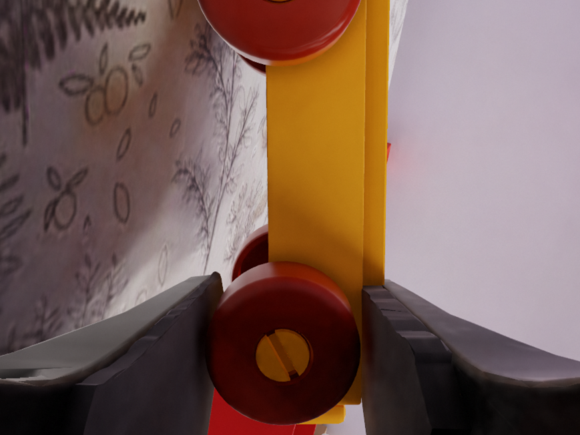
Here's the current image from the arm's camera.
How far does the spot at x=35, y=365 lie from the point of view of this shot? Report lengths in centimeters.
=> 6.4 cm
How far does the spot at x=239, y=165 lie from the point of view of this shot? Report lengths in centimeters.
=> 19.0 cm
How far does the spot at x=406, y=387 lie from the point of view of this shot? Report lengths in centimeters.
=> 7.6 cm
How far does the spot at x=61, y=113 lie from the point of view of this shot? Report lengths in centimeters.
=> 10.2 cm
